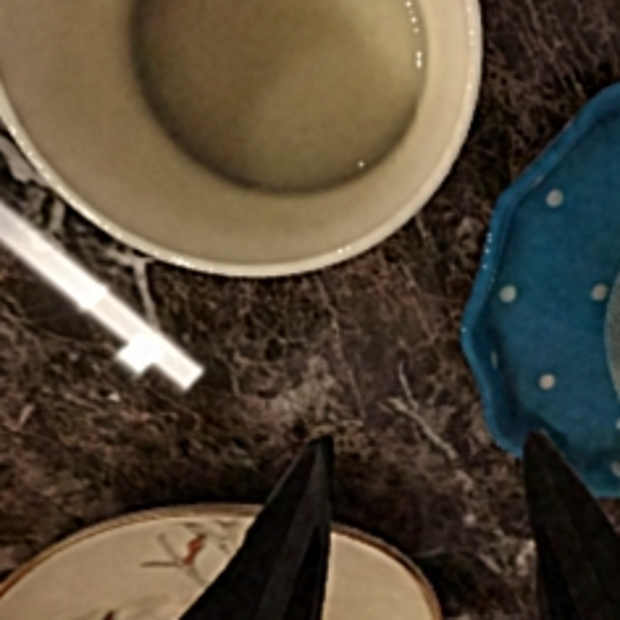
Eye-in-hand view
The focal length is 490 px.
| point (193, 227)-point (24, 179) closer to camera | Point (193, 227). |
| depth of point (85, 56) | 4.9 in. |
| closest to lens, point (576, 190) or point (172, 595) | Point (576, 190). |
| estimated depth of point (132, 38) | 6.0 in. |
